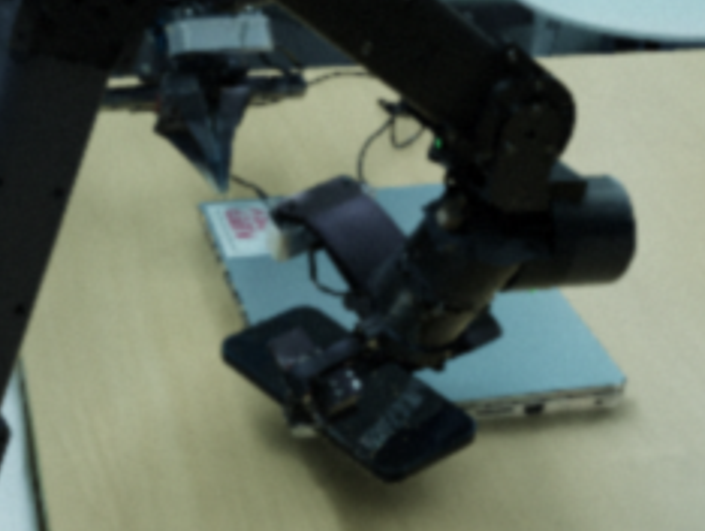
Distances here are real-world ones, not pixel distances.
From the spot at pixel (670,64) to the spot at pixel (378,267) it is 32.1 inches.
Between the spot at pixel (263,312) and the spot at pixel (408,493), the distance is 8.2 inches.
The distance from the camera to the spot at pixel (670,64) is 69.0 inches.
